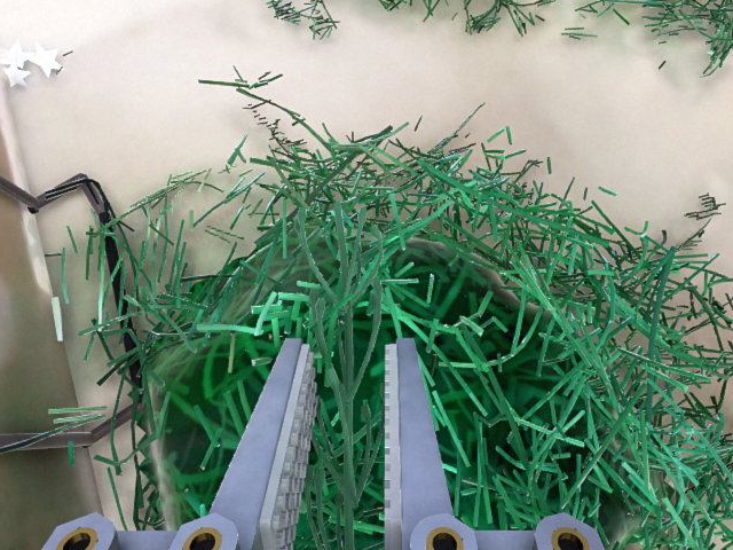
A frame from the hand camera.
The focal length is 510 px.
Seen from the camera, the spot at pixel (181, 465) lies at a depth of 219 millimetres.
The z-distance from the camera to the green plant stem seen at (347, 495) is 132 millimetres.
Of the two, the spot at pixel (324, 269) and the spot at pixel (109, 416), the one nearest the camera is the spot at pixel (324, 269).
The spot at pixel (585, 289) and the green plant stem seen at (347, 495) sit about 222 millimetres from each other.
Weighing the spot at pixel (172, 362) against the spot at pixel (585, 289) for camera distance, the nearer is the spot at pixel (172, 362).
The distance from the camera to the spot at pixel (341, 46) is 356 millimetres.
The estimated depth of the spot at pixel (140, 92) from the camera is 350 millimetres.
